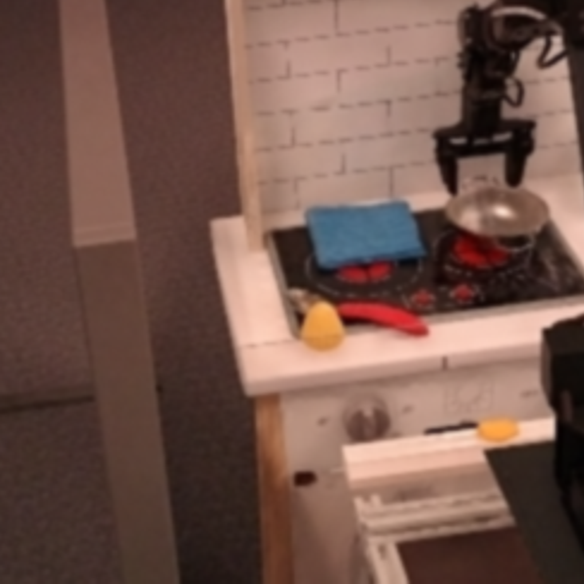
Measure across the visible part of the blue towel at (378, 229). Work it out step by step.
Physical span ≈ 10.3 cm
Opposite edges: (311, 239), (416, 225)
Span in the image = √((416 − 311)² + (239 − 225)²) = 106 px
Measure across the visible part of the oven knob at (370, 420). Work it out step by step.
Physical span ≈ 4.1 cm
Opposite edges: (342, 420), (389, 420)
Span in the image = 389 − 342 = 47 px
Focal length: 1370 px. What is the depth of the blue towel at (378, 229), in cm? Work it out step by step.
Distance from the camera = focal length × physical span / span in the image = 1370 × 10.3 / 106 = 133.1 cm
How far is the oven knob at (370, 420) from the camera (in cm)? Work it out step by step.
Distance from the camera = focal length × physical span / span in the image = 1370 × 4.1 / 47 = 119.5 cm
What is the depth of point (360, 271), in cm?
127.9
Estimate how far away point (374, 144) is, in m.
1.38
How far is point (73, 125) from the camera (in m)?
1.07
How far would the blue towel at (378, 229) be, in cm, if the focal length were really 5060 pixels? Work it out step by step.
Distance from the camera = focal length × physical span / span in the image = 5060 × 10.3 / 106 = 491.7 cm
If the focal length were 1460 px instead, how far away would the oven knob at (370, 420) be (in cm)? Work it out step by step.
Distance from the camera = focal length × physical span / span in the image = 1460 × 4.1 / 47 = 127.4 cm
